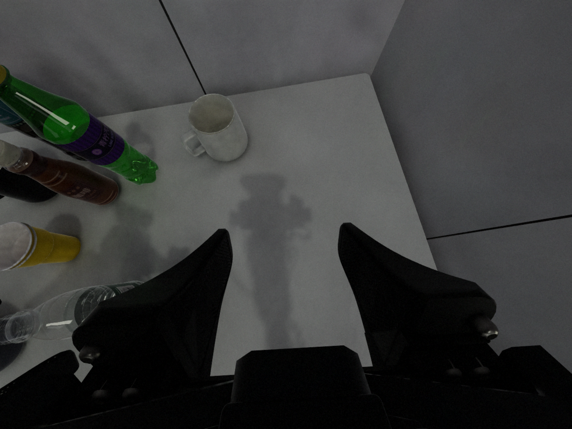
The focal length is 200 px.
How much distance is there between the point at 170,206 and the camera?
40.1cm

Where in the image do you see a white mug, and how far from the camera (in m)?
(225, 145), 0.368 m

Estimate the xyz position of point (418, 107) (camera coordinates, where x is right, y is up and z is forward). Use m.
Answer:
(0.244, 0.198, 0.366)

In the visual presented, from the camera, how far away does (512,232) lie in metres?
0.256

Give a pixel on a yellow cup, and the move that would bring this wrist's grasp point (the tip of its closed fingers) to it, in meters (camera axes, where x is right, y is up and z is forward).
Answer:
[63, 248], offset (-0.393, -0.045, 0.226)

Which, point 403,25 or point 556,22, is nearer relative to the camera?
point 556,22

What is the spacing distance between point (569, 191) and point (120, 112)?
738mm

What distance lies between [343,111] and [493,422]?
50.2 centimetres

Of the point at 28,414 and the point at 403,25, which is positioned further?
the point at 403,25

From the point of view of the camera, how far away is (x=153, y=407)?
0.127ft

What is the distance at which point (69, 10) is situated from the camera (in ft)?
0.919

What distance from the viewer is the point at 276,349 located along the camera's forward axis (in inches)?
1.23

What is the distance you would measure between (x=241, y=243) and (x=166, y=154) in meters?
0.257

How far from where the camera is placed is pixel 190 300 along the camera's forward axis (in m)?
0.068

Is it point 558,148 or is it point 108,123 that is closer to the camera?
point 558,148

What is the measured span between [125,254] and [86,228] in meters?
0.102

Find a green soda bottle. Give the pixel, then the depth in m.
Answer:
(68, 134), 0.249 m

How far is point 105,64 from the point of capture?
1.159 feet

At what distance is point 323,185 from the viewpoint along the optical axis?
0.408 meters

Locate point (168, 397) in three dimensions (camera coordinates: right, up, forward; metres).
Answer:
(-0.023, -0.036, 0.039)

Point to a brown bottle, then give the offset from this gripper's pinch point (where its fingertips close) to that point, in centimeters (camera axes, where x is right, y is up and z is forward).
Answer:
(81, 189), offset (-34.5, 5.7, 20.9)
